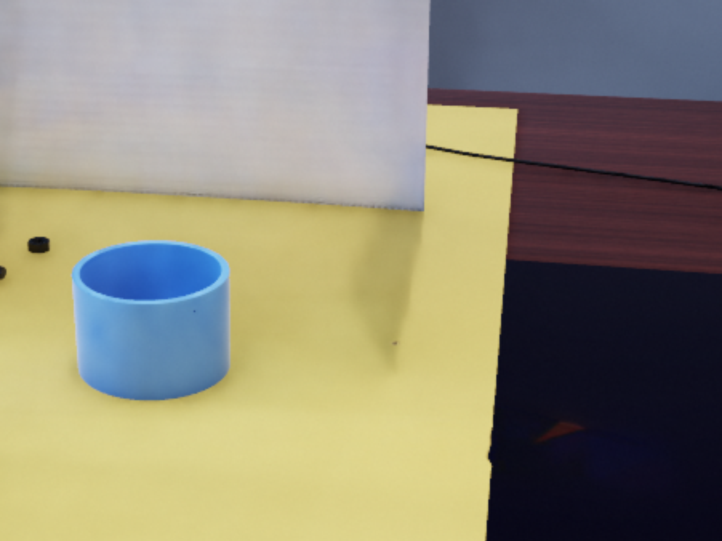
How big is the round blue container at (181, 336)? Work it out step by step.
True size ≈ 7.9 cm
Opposite edges: (75, 320), (230, 320)
Apparent size = 230 − 75 = 155 px
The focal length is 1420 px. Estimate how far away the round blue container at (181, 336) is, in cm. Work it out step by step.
Depth = focal length × true size / apparent size = 1420 × 7.9 / 155 = 72.4 cm
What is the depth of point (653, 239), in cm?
89.8
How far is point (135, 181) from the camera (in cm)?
97.8
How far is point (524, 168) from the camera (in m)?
1.02
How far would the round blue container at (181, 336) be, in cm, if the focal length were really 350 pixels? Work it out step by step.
Depth = focal length × true size / apparent size = 350 × 7.9 / 155 = 17.8 cm
